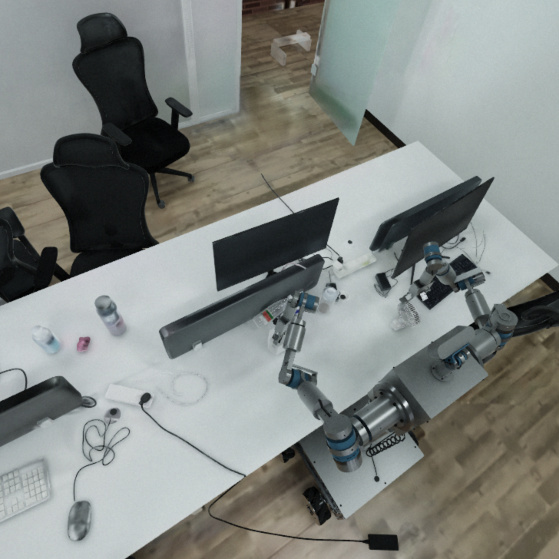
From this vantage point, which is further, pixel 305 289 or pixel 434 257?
pixel 305 289

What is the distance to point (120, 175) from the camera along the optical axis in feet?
6.79

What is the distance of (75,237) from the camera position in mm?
2255

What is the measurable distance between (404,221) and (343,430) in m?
1.31

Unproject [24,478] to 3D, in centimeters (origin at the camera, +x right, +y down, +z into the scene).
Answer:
(-95.5, 74.5, 147.0)

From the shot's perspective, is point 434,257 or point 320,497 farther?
point 320,497

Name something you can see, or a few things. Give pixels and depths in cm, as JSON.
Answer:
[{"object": "white keyboard", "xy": [17, 487], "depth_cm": 145.4}, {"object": "long dark grey panel", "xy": [20, 415], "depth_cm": 143.8}, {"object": "small white desk fan", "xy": [405, 316], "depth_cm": 190.8}, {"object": "chair", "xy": [160, 150], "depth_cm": 296.1}, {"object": "black monitor", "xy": [285, 239], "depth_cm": 183.7}]

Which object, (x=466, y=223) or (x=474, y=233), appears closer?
(x=466, y=223)

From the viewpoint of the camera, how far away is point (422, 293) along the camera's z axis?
5.649 ft

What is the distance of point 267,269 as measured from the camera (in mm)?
1965

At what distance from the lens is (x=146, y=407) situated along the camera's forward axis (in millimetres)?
1665

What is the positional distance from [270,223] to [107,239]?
1188mm

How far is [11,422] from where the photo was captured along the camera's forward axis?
4.733 feet

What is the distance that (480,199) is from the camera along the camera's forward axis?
6.781ft

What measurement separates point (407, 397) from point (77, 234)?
6.470ft

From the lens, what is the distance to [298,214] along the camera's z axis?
1733mm

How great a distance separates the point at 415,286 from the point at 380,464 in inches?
40.99

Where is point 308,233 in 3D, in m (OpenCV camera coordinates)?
(0.139, -0.226, 1.891)
